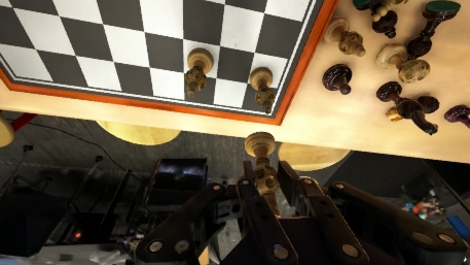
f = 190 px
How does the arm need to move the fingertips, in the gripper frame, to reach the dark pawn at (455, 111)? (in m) Go 0.323 meters to the right, 0.030 meters up and 0.127 meters forward.
